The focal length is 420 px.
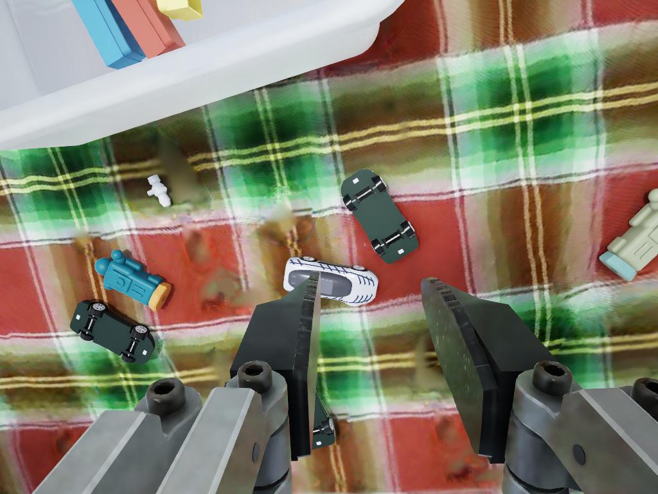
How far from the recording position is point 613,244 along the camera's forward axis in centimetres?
26.2

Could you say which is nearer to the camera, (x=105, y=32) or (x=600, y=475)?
(x=600, y=475)

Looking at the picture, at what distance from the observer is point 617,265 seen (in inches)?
10.08

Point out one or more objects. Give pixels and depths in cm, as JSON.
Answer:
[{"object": "black toy car", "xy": [367, 196], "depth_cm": 26.8}, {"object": "teal toy", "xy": [140, 287], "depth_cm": 29.9}]

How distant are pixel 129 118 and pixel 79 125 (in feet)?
0.09

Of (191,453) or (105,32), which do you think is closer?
(191,453)

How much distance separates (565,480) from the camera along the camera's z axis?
2.63 inches

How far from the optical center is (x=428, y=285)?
0.12 m

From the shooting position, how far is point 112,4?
0.26 m

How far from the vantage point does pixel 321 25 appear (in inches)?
5.45

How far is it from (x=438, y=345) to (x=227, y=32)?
12.1cm

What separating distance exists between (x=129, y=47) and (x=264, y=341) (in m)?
0.24

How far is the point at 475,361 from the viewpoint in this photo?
8.0cm

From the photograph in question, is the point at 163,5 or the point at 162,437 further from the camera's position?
the point at 163,5

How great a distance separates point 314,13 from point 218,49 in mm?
34

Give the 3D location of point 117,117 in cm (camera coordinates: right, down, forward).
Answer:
(-11.6, -7.1, 23.2)

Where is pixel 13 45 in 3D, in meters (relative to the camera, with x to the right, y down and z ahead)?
(-0.204, -0.129, 0.273)

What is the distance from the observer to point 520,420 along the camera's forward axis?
67mm
